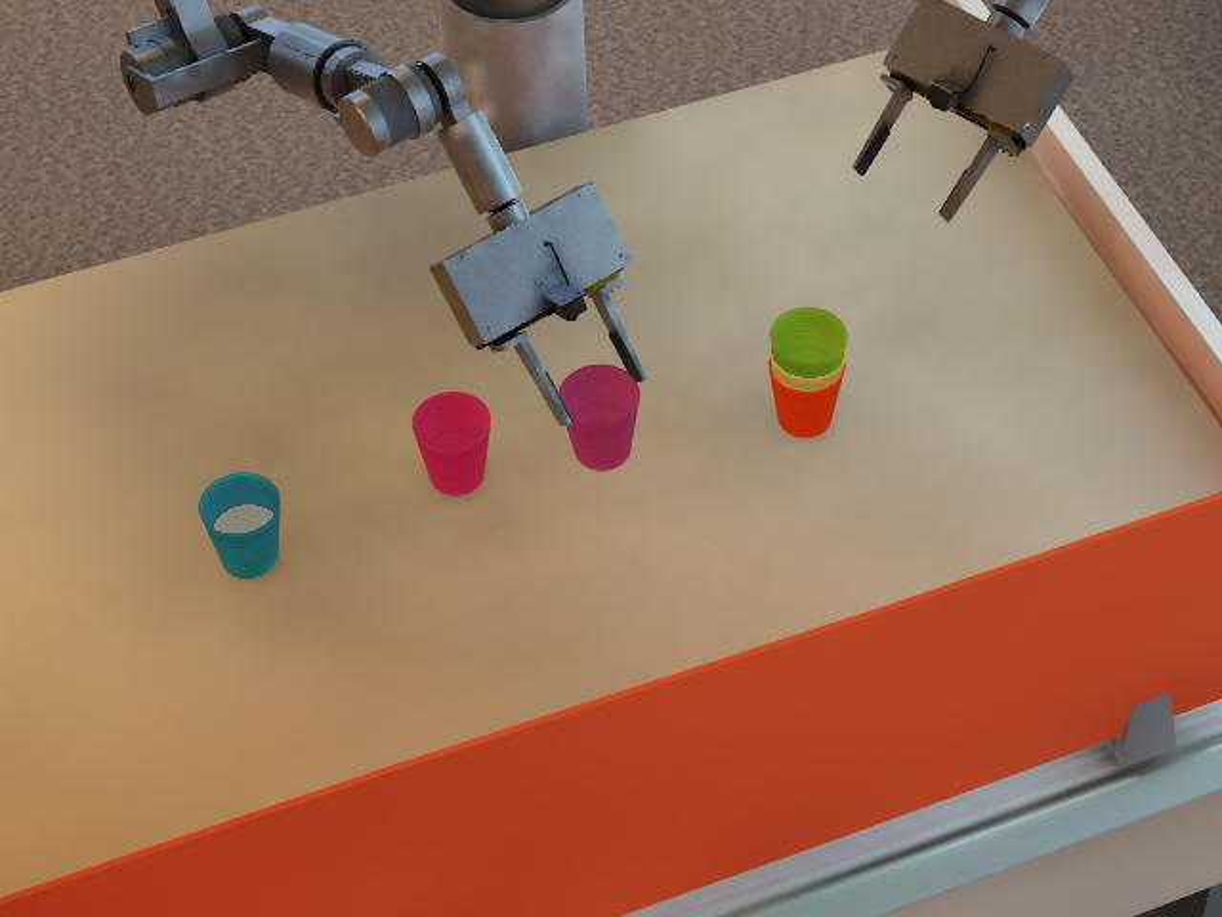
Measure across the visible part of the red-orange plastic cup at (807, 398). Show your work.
Actual span ≈ 6.2 cm
Endpoints: (773, 396), (836, 401)
Apparent span = sqrt((836 - 773)^2 + (401 - 396)^2) = 63 px
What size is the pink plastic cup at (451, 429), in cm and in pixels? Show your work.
Actual span ≈ 10.1 cm
Endpoints: (451, 392), (451, 496)
Apparent span = 496 - 392 = 104 px
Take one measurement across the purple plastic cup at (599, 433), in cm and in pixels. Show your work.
Actual span ≈ 10.1 cm
Endpoints: (599, 365), (599, 471)
Apparent span = 471 - 365 = 106 px
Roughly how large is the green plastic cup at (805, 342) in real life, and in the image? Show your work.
Actual span ≈ 7.4 cm
Endpoints: (771, 342), (847, 342)
Apparent span = 847 - 771 = 76 px
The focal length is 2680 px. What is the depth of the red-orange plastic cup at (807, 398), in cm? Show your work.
Depth = focal length * actual span / apparent span = 2680 * 6.2 / 63 = 263.7 cm
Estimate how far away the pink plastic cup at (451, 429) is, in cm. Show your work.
Depth = focal length * actual span / apparent span = 2680 * 10.1 / 104 = 260.3 cm
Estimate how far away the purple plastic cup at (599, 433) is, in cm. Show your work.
Depth = focal length * actual span / apparent span = 2680 * 10.1 / 106 = 255.4 cm
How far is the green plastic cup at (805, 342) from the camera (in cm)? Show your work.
Depth = focal length * actual span / apparent span = 2680 * 7.4 / 76 = 260.9 cm
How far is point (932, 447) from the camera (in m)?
2.655
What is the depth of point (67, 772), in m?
2.392
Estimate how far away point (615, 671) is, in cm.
247.0
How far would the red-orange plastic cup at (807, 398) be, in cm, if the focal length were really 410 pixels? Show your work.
Depth = focal length * actual span / apparent span = 410 * 6.2 / 63 = 40.3 cm
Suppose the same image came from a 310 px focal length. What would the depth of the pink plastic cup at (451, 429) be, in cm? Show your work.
Depth = focal length * actual span / apparent span = 310 * 10.1 / 104 = 30.1 cm
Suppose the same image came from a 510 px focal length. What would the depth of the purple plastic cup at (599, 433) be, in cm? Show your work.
Depth = focal length * actual span / apparent span = 510 * 10.1 / 106 = 48.6 cm
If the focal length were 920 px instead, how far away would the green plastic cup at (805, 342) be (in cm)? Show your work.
Depth = focal length * actual span / apparent span = 920 * 7.4 / 76 = 89.6 cm
